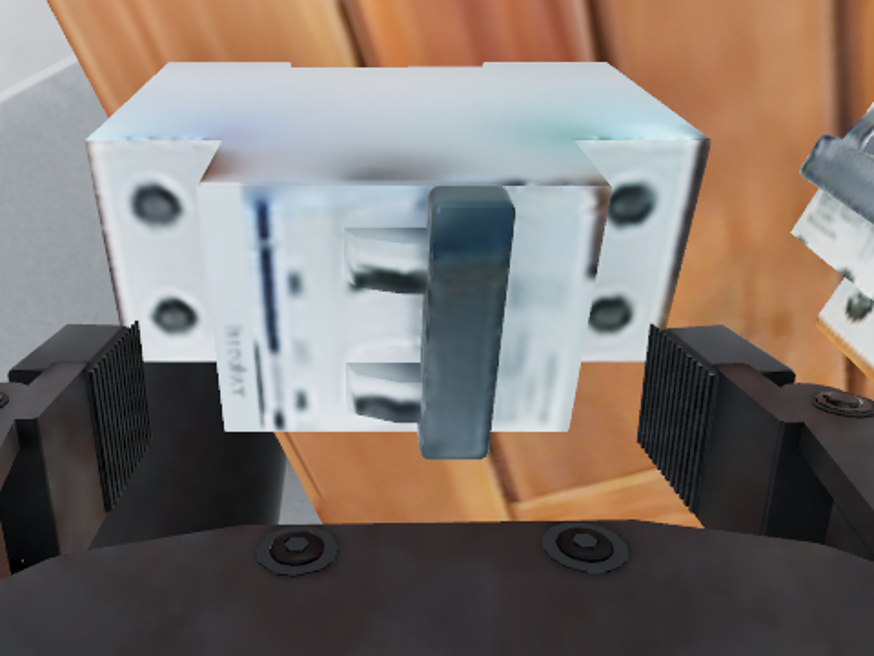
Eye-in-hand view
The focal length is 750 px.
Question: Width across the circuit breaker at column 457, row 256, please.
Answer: 9.1 cm

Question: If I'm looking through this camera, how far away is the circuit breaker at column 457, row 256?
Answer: 9.0 cm

